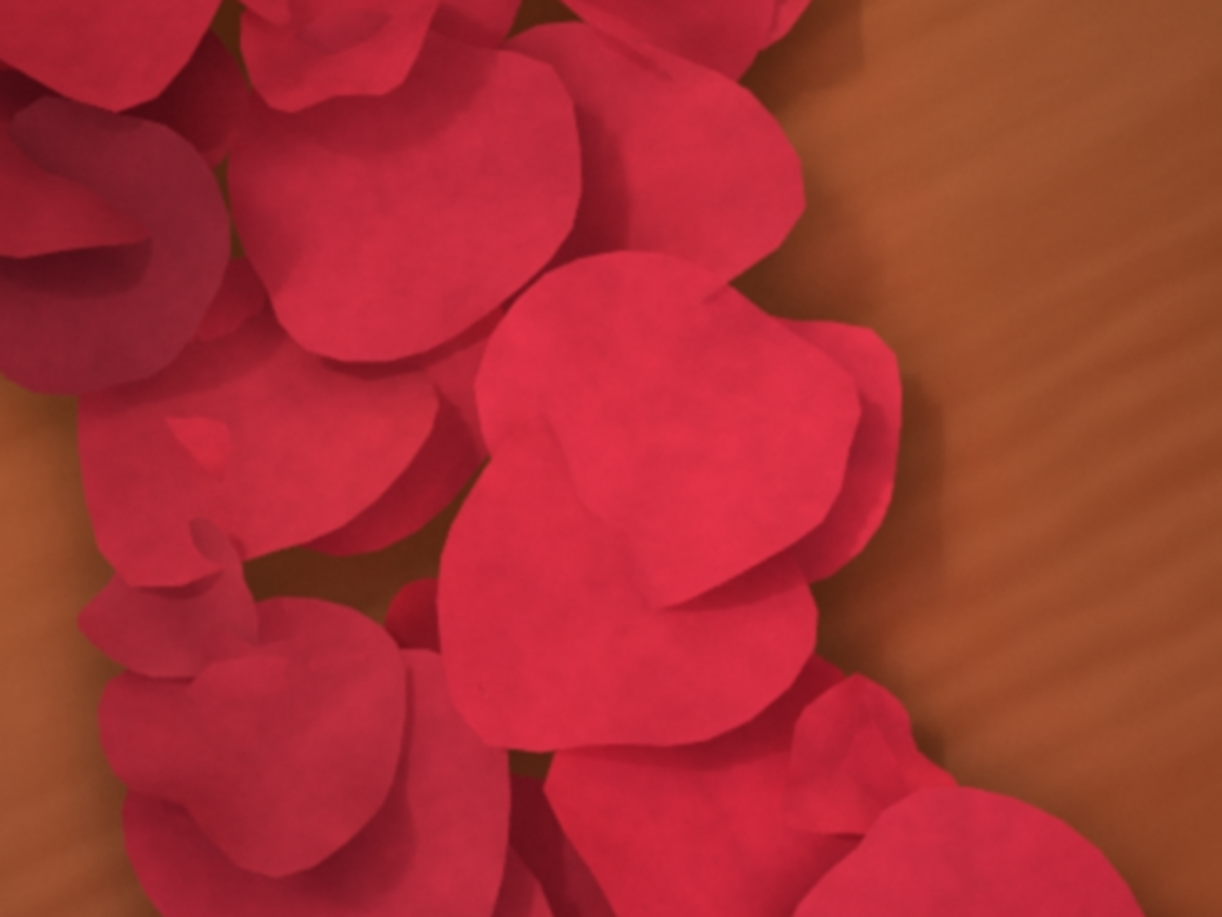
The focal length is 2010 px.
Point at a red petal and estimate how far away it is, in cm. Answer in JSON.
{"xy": [664, 685], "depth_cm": 21.2}
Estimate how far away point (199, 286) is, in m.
0.223
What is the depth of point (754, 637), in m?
0.212
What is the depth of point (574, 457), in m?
0.221
